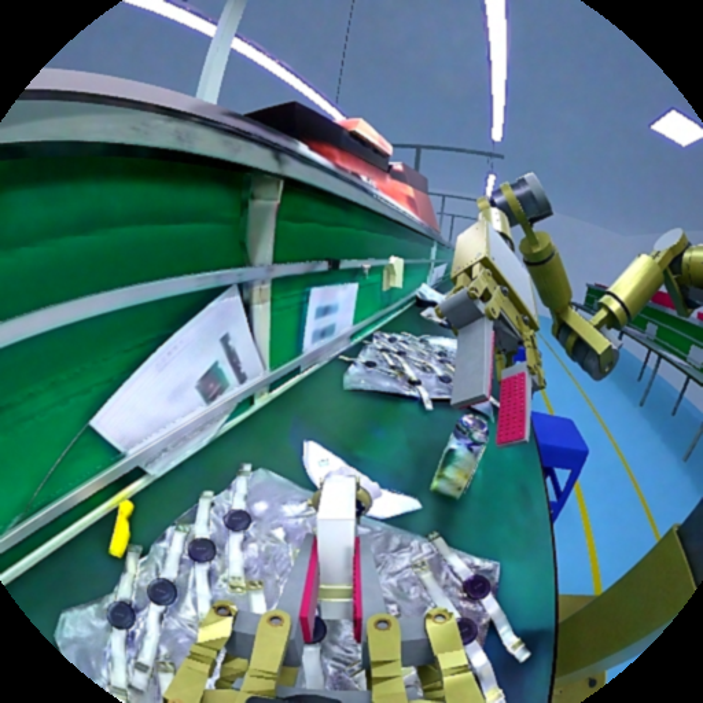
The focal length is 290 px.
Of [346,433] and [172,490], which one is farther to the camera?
[346,433]

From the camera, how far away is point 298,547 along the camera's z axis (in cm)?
28.3

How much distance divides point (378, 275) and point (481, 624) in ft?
3.61

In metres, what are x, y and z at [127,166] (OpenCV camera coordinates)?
(-0.263, -0.216, 0.216)

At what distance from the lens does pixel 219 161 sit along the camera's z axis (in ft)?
0.98

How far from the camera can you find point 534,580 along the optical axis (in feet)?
0.78

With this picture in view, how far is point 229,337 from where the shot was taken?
1.448 ft

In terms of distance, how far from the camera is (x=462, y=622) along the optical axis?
0.19 metres

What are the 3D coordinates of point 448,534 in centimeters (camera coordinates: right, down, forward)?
(13.3, 25.2, 32.7)

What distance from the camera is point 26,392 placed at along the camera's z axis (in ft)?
0.55

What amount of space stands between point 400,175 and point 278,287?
2.738ft

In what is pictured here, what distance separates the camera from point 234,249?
0.43m

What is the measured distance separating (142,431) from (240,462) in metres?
0.17

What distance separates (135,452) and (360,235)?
81.9 centimetres

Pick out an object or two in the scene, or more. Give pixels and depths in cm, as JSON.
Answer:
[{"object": "metal rail", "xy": [154, 442], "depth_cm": 33.4}, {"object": "pale pink block", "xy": [370, 132], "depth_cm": 65.6}, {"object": "dark rectangular block", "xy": [316, 125], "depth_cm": 46.9}, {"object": "silvery sheet", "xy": [357, 382], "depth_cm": 69.9}, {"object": "white paper sheet", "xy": [175, 374], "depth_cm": 35.6}, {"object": "watch", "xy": [157, 606], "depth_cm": 16.1}]

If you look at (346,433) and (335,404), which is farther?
(335,404)

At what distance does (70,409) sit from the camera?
0.22 metres

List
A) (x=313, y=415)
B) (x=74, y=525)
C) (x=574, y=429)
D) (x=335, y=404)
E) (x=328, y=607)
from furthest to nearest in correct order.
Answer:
(x=574, y=429) → (x=335, y=404) → (x=313, y=415) → (x=74, y=525) → (x=328, y=607)
